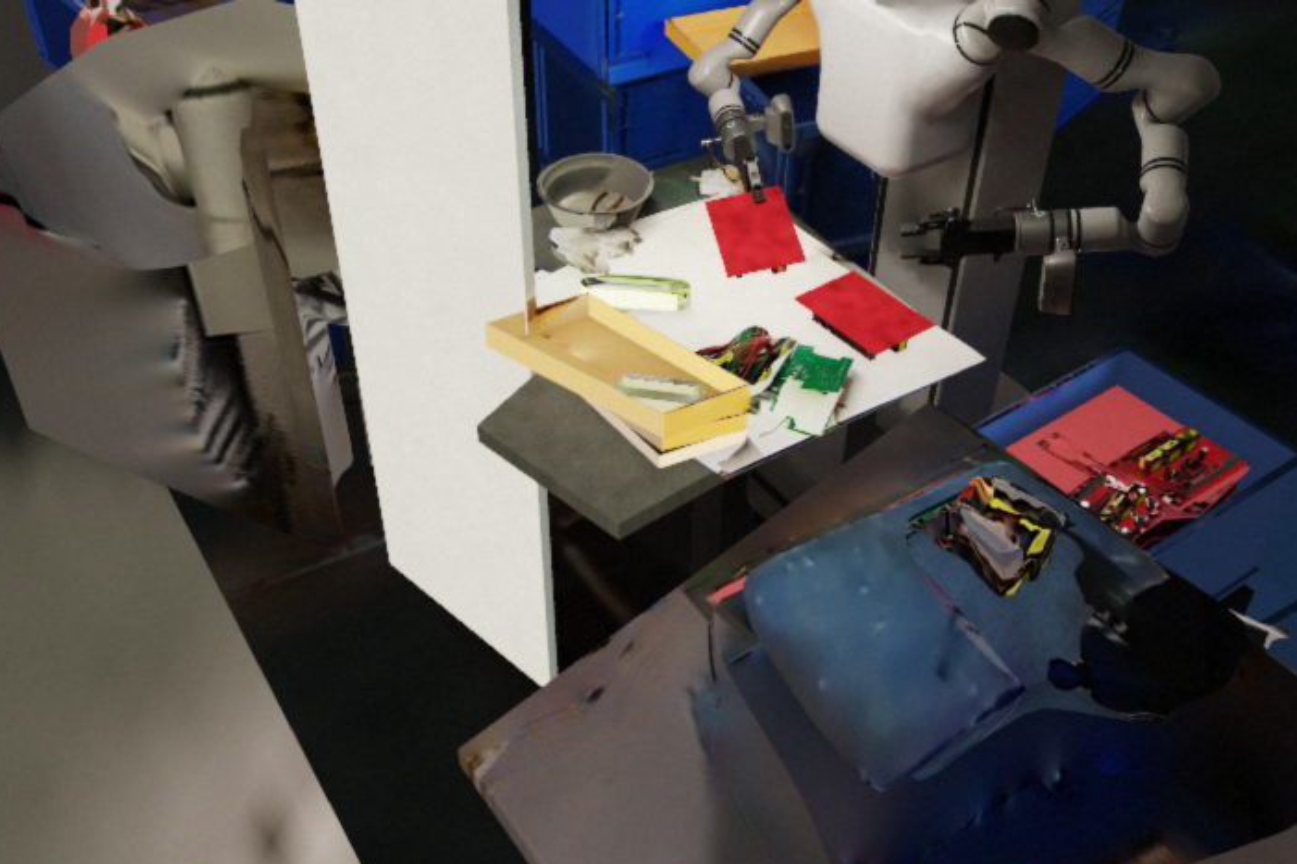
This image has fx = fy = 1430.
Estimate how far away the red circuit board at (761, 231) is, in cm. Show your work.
Real size ~ 12.5 cm
Edge pixels: (718, 244), (792, 222)
Apparent size = sqrt((792 - 718)**2 + (244 - 222)**2) = 77 px
Depth = focal length * real size / apparent size = 1430 * 12.5 / 77 = 232.1 cm
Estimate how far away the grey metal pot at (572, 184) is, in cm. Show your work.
Real size ~ 19.2 cm
Edge pixels: (537, 191), (651, 191)
Apparent size = 651 - 537 = 114 px
Depth = focal length * real size / apparent size = 1430 * 19.2 / 114 = 240.8 cm
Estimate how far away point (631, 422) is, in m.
1.981
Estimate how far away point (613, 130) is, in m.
3.047
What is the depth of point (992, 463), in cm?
203.9
